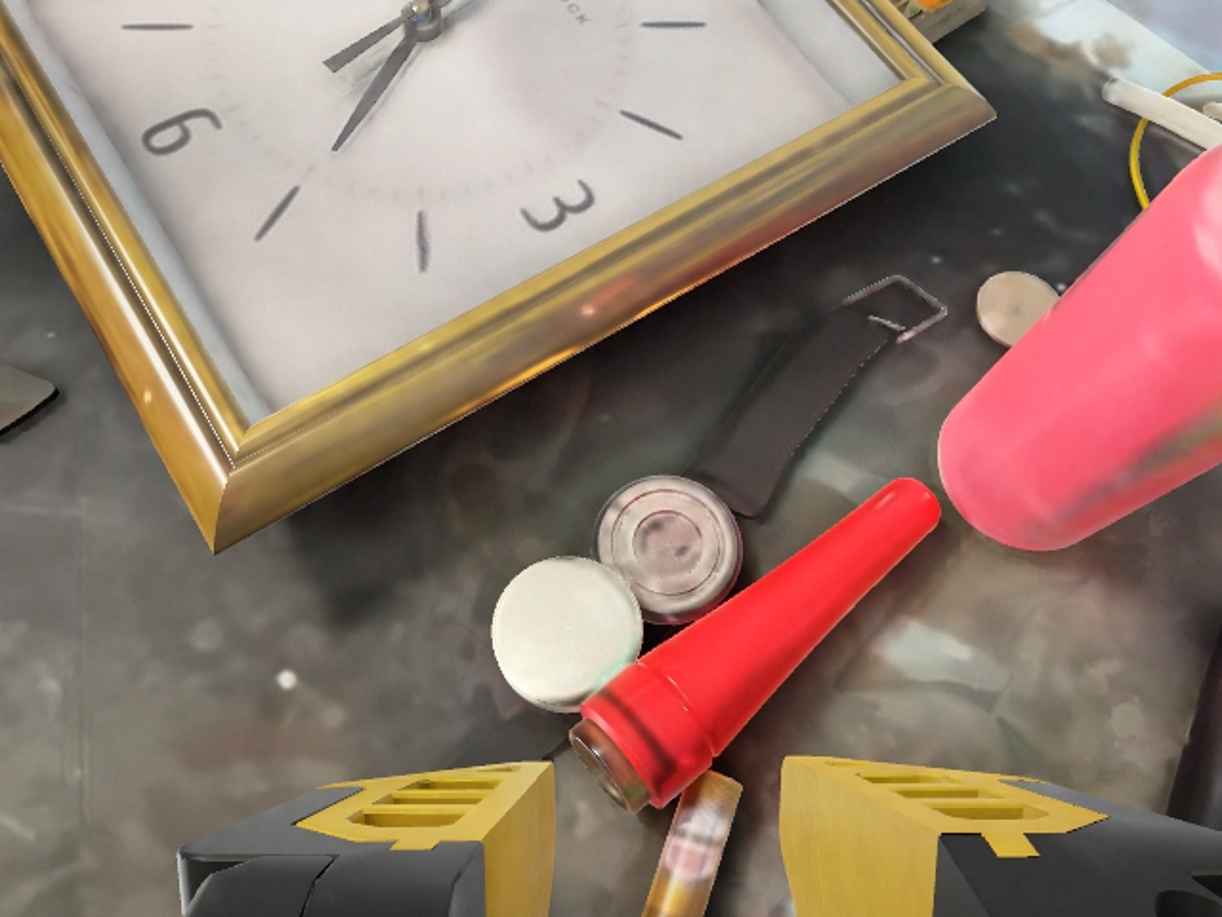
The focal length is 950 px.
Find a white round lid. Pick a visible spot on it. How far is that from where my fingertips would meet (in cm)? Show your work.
Where the fingertips would meet: at (671, 806), depth ≈ 14.3 cm
White round lid: at (548, 629), depth ≈ 24.6 cm
Ahead = object depth - fingertip depth = 24.6 - 14.3 = 10.3 cm
Right of the fingertips ≈ -2.5 cm
Down from the fingertips ≈ -0.8 cm
Total distance = √(ahead² + right² + down²) = √(10.3² + (-2.5)² + (-0.8)²) = 10.6 cm
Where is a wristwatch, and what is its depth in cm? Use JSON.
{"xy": [661, 533], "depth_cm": 26.7}
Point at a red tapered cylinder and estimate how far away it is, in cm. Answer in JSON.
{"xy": [741, 654], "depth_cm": 23.7}
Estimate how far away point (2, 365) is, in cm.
27.9
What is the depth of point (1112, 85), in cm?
33.8
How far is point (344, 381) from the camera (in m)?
0.242
